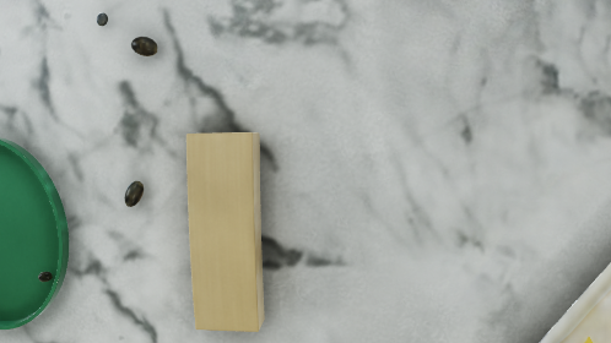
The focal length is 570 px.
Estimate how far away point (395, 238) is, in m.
0.220
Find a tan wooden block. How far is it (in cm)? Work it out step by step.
Pixel: (220, 202)
Edges: (222, 132), (228, 330)
Span in pixels = sqrt((228 - 222)**2 + (330 - 132)**2) = 198 px
Actual span ~ 7.4 cm
Distance from the camera = focal length * actual span / span in pixels = 570 * 7.4 / 198 = 21.3 cm
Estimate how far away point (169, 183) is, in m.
0.215
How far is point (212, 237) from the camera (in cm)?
20.2
